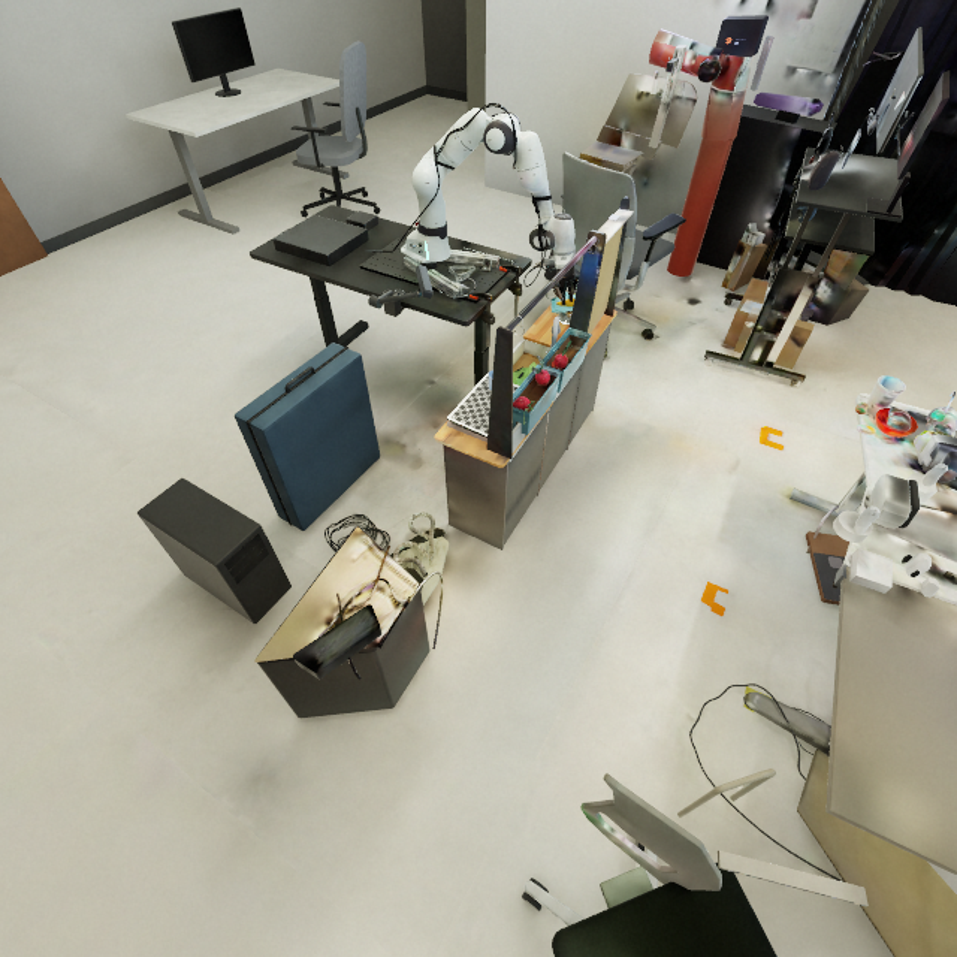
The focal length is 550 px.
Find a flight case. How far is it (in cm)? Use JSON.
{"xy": [326, 426], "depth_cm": 223.5}
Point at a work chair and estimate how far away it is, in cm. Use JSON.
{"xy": [684, 854], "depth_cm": 108.3}
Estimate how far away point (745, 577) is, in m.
2.26
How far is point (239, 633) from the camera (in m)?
2.09
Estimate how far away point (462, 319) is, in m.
2.22
